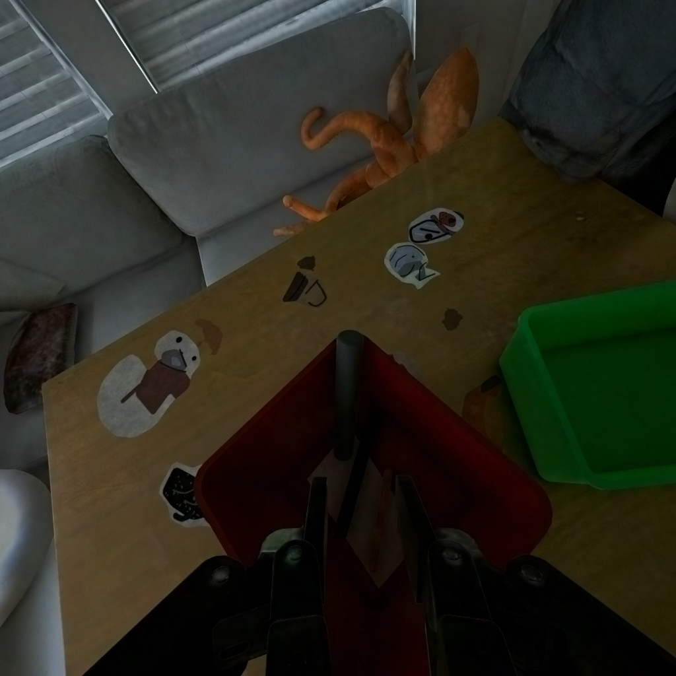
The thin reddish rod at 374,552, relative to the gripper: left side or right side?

Right

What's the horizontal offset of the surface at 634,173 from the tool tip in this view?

Right: 29.4 cm

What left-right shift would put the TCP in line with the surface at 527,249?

Right: 16.8 cm

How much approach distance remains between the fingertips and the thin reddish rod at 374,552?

7.2 cm

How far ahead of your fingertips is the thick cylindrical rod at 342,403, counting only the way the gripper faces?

7.5 cm

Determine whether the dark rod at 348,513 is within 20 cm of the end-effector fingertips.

Yep

